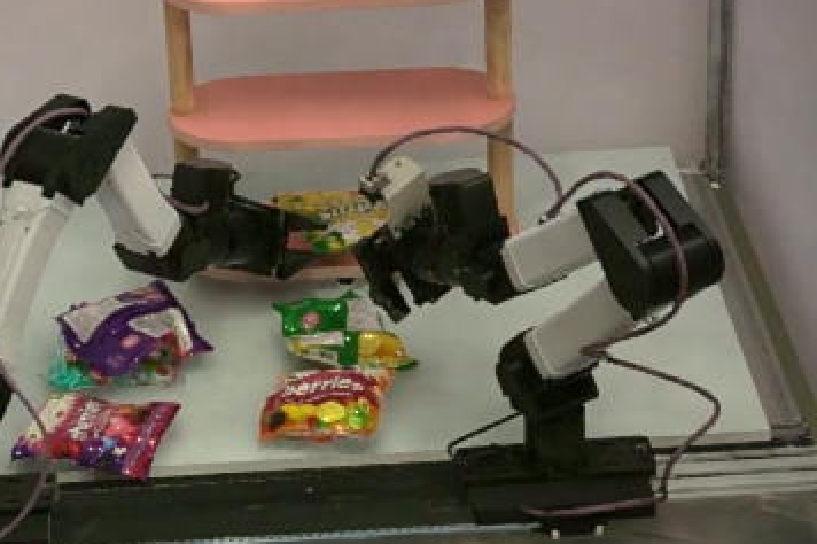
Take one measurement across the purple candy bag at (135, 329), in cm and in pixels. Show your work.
Actual size ≈ 14.7 cm
Edges: (69, 349), (188, 313)
Apparent size = sqrt((188 - 69)^2 + (349 - 313)^2) = 124 px
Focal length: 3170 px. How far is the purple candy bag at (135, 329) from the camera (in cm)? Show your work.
Distance from the camera = focal length * actual size / apparent size = 3170 * 14.7 / 124 = 375.8 cm
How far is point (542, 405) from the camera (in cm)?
320.0
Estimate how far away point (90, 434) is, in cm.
335.1
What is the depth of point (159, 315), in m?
3.526
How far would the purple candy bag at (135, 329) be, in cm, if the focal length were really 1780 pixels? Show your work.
Distance from the camera = focal length * actual size / apparent size = 1780 * 14.7 / 124 = 211.0 cm
